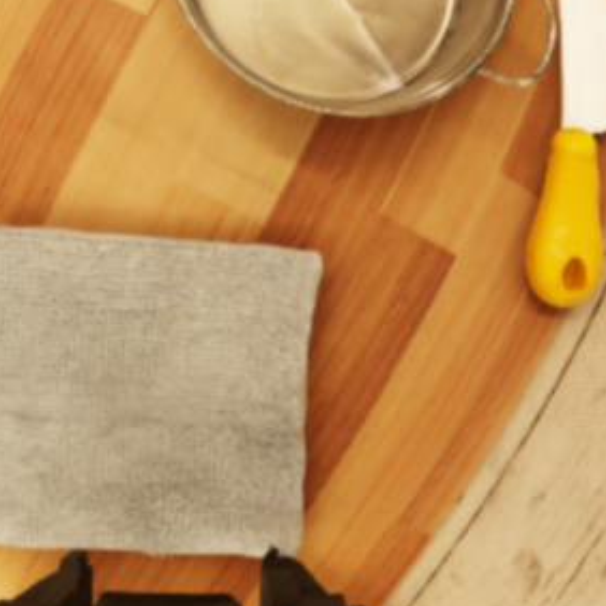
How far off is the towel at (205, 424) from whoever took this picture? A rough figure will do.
Around 19 cm
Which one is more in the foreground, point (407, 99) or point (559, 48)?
Point (407, 99)
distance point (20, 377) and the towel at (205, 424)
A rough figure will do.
Around 6 cm
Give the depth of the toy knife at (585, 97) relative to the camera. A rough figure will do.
Around 19 cm
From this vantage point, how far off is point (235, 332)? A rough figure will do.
Around 18 cm
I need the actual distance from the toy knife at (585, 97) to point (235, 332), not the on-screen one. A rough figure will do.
Around 14 cm
